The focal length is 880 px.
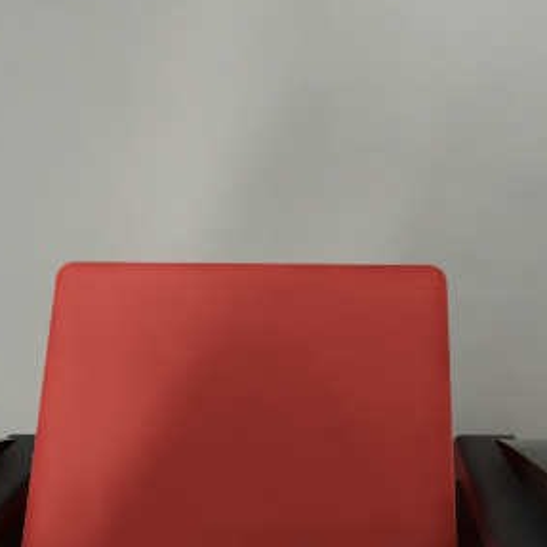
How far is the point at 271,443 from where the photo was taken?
0.255 ft

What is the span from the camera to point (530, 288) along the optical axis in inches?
6.67

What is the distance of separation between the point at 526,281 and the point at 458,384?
25 millimetres

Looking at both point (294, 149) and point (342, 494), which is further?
point (294, 149)

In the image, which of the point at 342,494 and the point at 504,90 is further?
the point at 504,90

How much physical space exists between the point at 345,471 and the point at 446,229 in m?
0.105

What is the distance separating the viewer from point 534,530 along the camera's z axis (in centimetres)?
7.2

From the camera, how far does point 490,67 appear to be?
18.5cm

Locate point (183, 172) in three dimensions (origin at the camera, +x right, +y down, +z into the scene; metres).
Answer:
(-0.018, -0.021, 0.182)

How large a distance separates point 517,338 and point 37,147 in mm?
105

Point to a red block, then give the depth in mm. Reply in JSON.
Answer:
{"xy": [237, 433], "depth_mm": 78}

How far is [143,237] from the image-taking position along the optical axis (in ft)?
0.584

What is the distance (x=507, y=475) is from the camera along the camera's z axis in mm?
84

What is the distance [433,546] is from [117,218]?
0.120 meters

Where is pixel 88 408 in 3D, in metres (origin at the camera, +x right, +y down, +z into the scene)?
(-0.016, 0.012, 0.080)

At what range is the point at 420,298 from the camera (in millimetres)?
81

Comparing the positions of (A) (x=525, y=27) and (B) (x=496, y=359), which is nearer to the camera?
(B) (x=496, y=359)

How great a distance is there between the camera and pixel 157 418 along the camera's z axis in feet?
0.259
